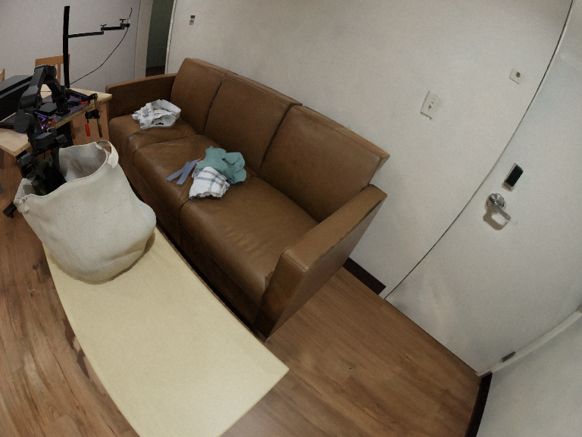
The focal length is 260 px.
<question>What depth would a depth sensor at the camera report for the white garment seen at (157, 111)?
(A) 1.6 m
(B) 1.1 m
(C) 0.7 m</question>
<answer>(A) 1.6 m</answer>
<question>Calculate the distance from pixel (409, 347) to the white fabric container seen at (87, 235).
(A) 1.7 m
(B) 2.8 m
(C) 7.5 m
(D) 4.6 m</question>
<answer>(A) 1.7 m</answer>
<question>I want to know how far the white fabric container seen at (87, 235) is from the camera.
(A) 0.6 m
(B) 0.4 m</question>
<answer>(A) 0.6 m</answer>
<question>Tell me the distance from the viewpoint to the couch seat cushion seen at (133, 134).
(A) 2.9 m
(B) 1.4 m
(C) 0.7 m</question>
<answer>(B) 1.4 m</answer>
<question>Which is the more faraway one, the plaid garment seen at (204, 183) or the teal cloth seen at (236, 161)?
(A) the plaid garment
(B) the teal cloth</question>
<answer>(B) the teal cloth</answer>
